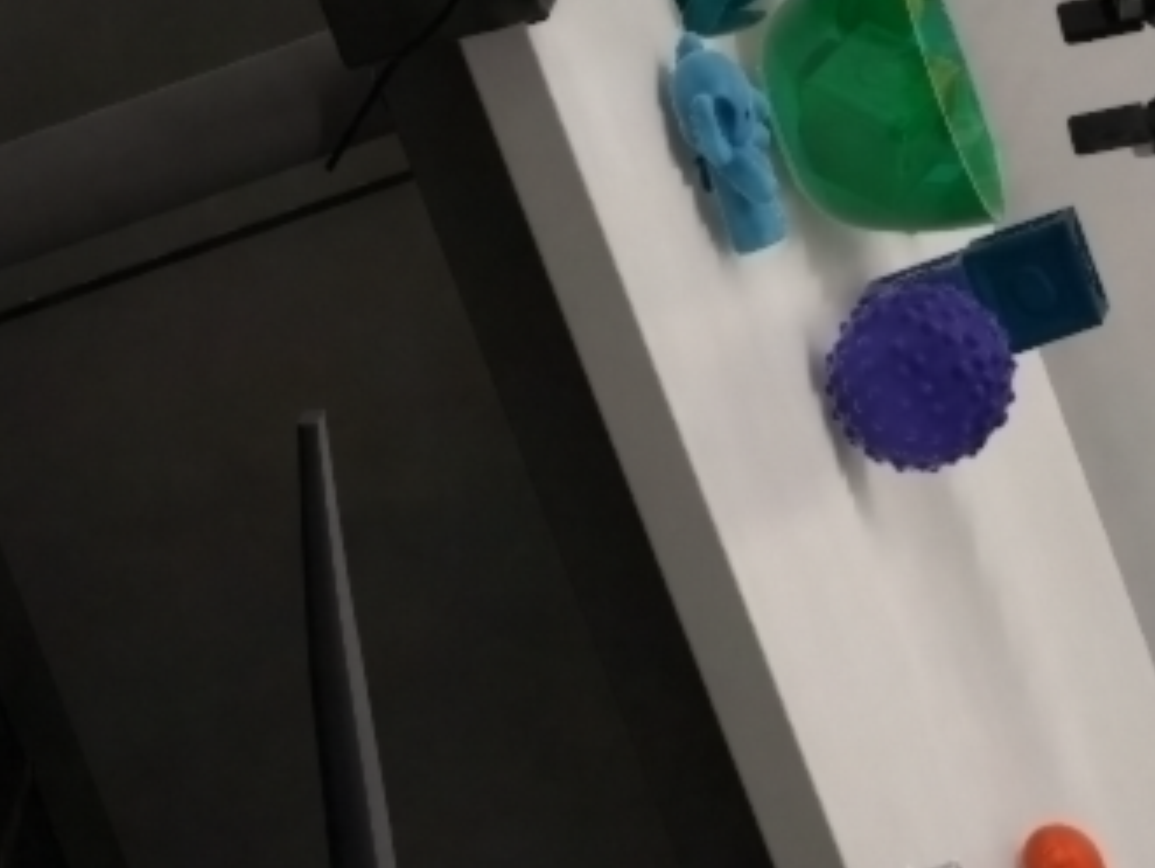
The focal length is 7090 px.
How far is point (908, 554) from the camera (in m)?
3.270
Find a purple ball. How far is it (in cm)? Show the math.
Position in the image: (925, 376)
Opposite edges: (829, 376), (1015, 376)
Size in pixels = 1015 - 829 = 186 px
Real size ~ 8.3 cm
Depth = focal length * real size / size in pixels = 7090 * 8.3 / 186 = 316.4 cm
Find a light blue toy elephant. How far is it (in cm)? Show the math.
Position in the image: (705, 78)
Opposite edges: (693, 32), (772, 244)
Size in pixels = sqrt((772 - 693)**2 + (244 - 32)**2) = 226 px
Real size ~ 9.7 cm
Depth = focal length * real size / size in pixels = 7090 * 9.7 / 226 = 304.3 cm
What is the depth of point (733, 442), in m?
2.902
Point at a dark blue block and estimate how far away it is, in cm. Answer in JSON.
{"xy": [1009, 264], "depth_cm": 337.6}
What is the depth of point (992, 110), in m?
3.994
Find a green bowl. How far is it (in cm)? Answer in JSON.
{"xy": [869, 89], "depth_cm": 325.0}
